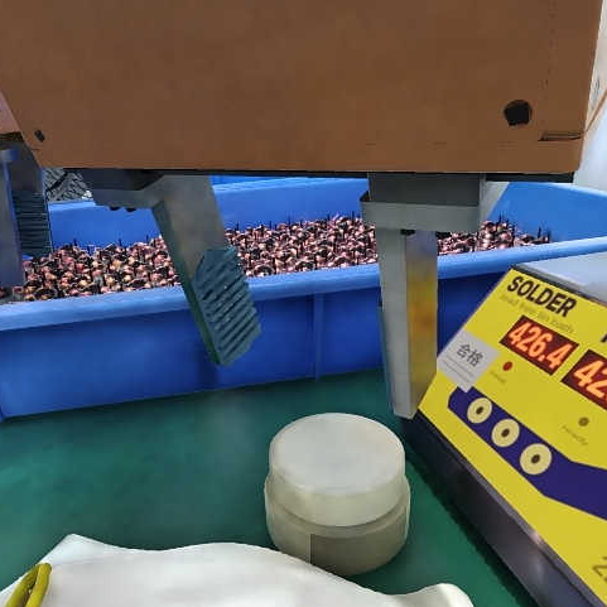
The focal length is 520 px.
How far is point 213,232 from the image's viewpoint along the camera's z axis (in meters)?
0.187

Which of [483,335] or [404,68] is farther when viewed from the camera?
[483,335]

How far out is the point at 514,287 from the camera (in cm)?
23.3

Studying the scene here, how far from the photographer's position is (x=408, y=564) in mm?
192

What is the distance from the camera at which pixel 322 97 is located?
0.353ft

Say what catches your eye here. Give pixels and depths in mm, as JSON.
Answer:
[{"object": "round off-white container", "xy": [326, 540], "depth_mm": 180}]

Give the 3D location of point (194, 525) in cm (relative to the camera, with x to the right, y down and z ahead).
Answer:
(-4.6, 9.4, 21.2)

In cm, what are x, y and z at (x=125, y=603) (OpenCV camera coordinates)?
(-5.7, 9.7, 15.8)

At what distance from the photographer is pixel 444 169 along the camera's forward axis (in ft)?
0.340

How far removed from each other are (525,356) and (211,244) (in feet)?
0.417

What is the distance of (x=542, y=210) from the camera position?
1.736ft

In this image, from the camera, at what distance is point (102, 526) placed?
211 mm

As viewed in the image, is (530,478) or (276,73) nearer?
(276,73)

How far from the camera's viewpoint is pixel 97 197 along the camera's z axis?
0.169 metres

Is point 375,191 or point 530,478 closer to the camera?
point 375,191

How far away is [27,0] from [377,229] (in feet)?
0.343

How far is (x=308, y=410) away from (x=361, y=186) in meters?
0.426

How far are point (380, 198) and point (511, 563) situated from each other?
0.451ft
